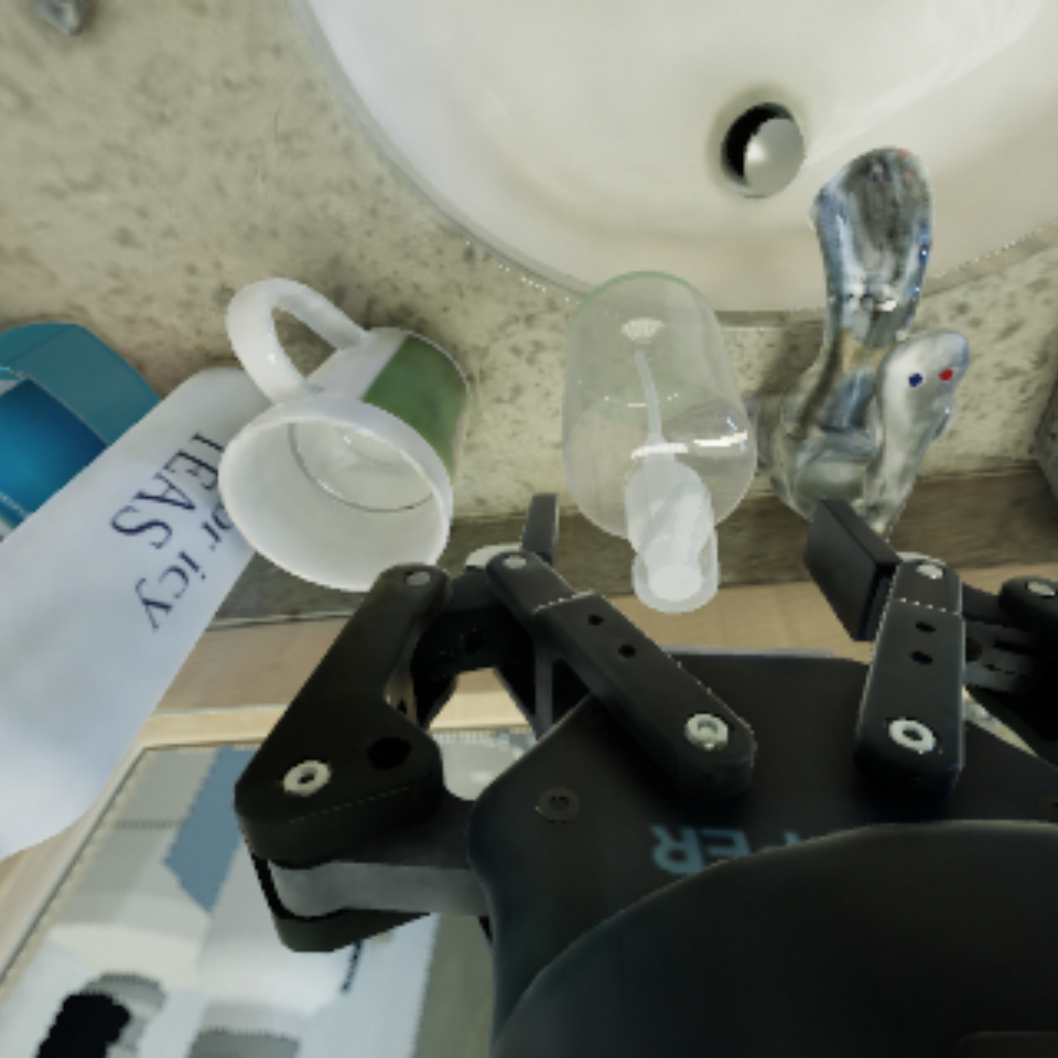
What is the longest dimension of the white mug at pixel 322,510? In cm, please.
about 11.9 cm

From this photo, how wide is the white mug at pixel 322,510? In cm, please.
about 8.3 cm

Can you estimate how wide the pump bottle at pixel 656,477 actually is? In cm, please.
about 6.9 cm

For this image, determine the depth of the faucet at pixel 891,464. In cm, please.
about 21.5 cm

Is it the white mug at pixel 322,510 or the pump bottle at pixel 656,477 that's closer to the camera?
the pump bottle

